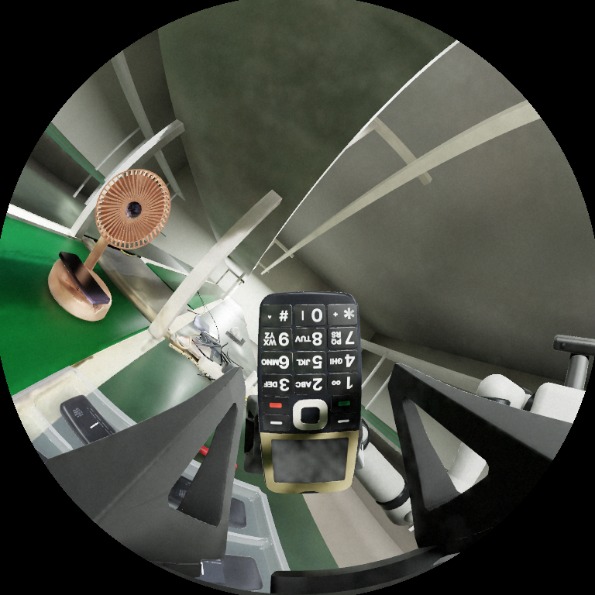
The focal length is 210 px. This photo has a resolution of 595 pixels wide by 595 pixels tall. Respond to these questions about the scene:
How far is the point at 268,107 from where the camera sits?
0.259 metres

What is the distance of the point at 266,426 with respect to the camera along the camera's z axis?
0.083 metres

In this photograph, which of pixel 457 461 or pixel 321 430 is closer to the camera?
pixel 321 430

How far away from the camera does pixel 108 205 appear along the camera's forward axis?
24.5 centimetres

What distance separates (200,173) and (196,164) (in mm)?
68

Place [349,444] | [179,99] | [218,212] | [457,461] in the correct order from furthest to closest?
[218,212]
[179,99]
[457,461]
[349,444]

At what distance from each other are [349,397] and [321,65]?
1.124 ft

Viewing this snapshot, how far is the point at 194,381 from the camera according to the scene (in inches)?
16.69

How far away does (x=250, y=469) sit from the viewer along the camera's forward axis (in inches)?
4.35

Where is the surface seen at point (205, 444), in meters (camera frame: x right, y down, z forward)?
(-0.151, 0.241, 0.261)

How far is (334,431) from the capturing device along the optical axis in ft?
0.272

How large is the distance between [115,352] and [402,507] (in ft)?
1.825

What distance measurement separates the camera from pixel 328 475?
79 millimetres

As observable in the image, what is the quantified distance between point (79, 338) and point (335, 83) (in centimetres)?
52.6

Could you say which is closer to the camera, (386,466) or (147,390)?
(386,466)

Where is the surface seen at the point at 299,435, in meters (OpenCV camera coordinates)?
(0.001, 0.064, 0.083)

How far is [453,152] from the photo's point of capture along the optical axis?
456mm
